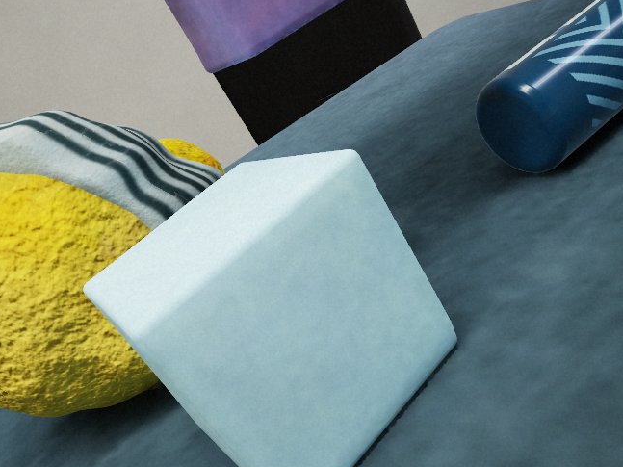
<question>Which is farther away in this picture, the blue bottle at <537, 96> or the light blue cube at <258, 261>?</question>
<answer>the blue bottle</answer>
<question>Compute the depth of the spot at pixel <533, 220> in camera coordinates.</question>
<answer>20 cm</answer>
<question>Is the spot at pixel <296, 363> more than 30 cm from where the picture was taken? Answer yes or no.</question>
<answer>no</answer>
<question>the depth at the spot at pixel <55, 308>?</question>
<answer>19 cm</answer>
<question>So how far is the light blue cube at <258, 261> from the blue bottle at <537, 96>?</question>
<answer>13 cm</answer>
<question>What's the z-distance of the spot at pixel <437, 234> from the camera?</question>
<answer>22 cm</answer>
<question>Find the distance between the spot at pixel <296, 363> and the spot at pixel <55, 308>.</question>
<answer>10 cm</answer>
